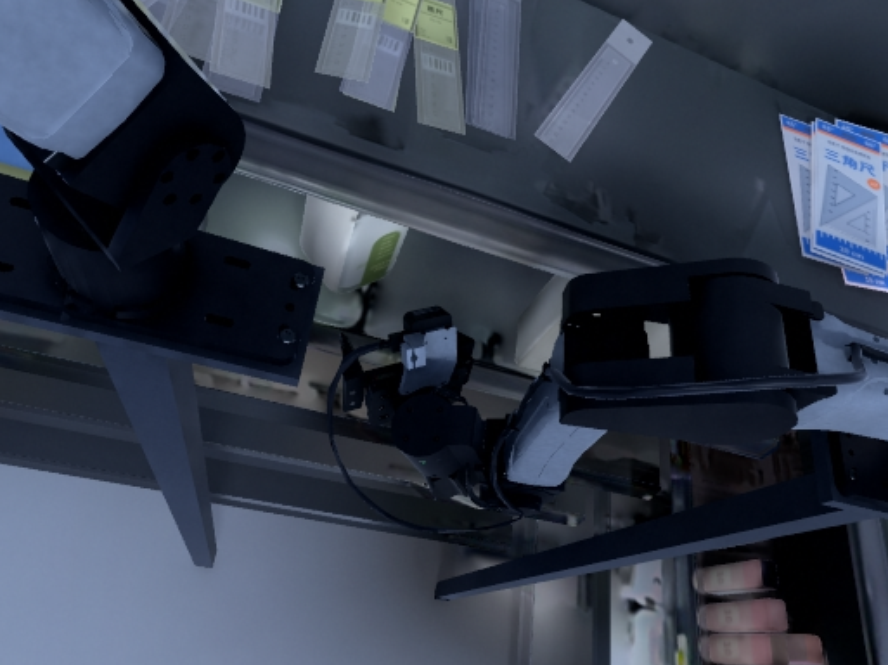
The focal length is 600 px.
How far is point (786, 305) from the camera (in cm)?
33.5
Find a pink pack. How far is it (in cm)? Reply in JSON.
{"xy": [734, 617], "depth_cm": 106.1}
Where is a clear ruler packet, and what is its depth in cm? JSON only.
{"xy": [494, 30], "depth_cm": 54.5}
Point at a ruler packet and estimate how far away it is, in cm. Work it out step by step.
Location: (231, 42)
Edges: (213, 36), (273, 40)
Size in pixels = √((273 - 213)² + (40 - 36)²) = 60 px
True size ≈ 4.2 cm
Distance from the camera = focal length × true size / size in pixels = 600 × 4.2 / 60 = 42.0 cm
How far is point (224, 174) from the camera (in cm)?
26.2
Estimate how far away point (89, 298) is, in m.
0.31
